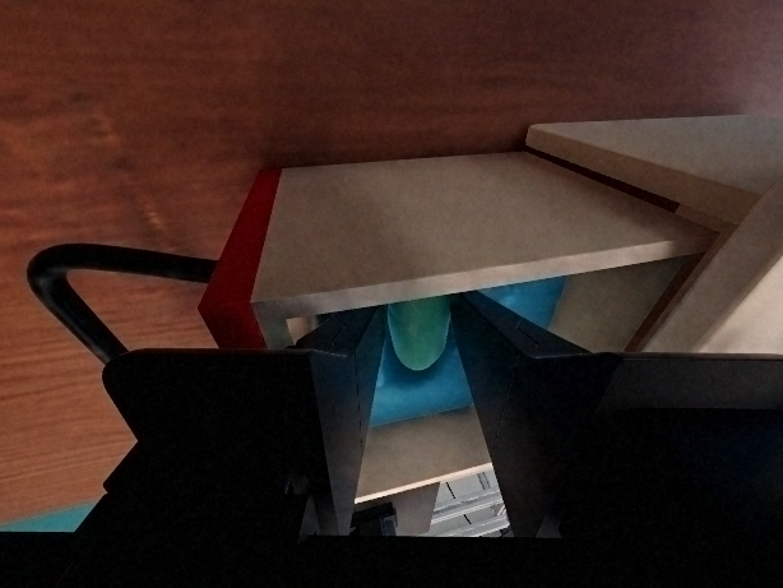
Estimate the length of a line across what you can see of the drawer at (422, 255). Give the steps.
Actual span: about 18.2 cm
Edges: (27, 266), (710, 248)
Span in the image = sqrt((710 - 27)^2 + (266 - 248)^2) = 683 px
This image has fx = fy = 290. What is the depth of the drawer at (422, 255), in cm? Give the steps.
Depth = focal length * actual span / span in the image = 290 * 18.2 / 683 = 7.7 cm
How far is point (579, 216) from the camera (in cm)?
8.1
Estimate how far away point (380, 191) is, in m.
0.10
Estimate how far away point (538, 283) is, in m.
0.12
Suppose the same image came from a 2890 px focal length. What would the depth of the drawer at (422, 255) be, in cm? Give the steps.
Depth = focal length * actual span / span in the image = 2890 * 18.2 / 683 = 77.0 cm
